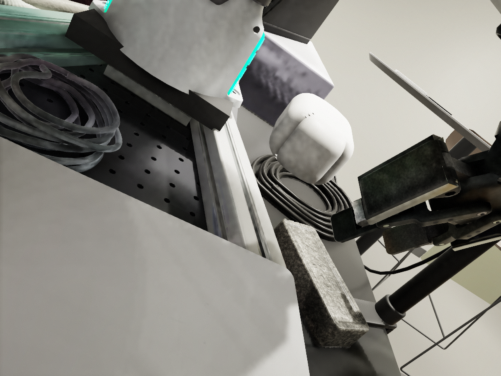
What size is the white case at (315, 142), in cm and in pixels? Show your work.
True size ≈ 11.4 cm
Opposite edges: (279, 115), (344, 164)
Size in the image = √((344 - 279)² + (164 - 115)²) = 81 px
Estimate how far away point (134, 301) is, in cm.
18.3
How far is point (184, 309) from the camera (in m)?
0.196
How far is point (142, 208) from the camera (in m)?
0.230
